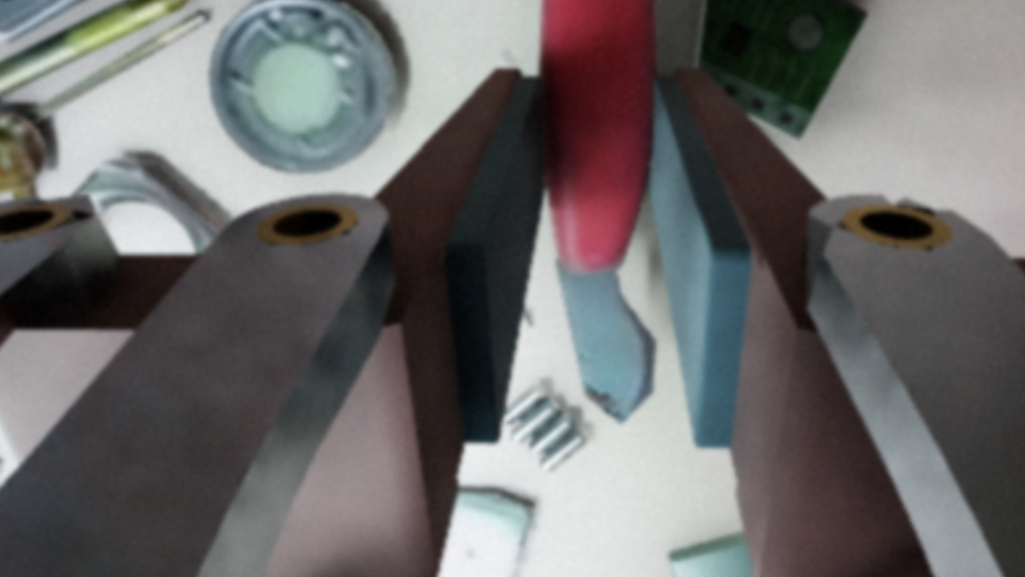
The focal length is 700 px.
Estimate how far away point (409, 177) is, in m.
0.064
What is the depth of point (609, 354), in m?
0.116
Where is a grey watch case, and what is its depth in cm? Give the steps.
Position in the image: (288, 117)
Edges: (208, 81), (395, 81)
Size in the image = 395 − 208 = 187 px
True size ≈ 3.4 cm
Distance from the camera = focal length × true size / size in the image = 700 × 3.4 / 187 = 12.7 cm
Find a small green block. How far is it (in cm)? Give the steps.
Position in the image: (778, 46)
Edges: (701, 8), (832, 77)
Size in the image = √((832 − 701)² + (77 − 8)²) = 148 px
True size ≈ 2.6 cm
Distance from the camera = focal length × true size / size in the image = 700 × 2.6 / 148 = 12.3 cm
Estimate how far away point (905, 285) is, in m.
0.035
